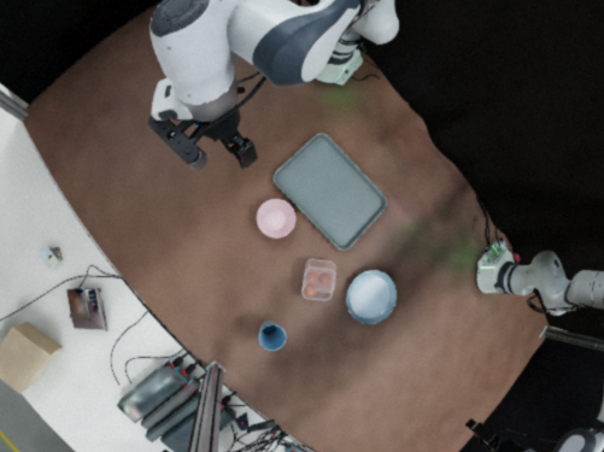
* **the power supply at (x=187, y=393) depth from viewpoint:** 84.5 centimeters
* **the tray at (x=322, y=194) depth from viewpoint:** 102.2 centimeters
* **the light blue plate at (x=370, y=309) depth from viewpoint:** 102.8 centimeters
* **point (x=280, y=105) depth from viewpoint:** 101.2 centimeters
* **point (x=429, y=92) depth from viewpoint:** 97.6 centimeters
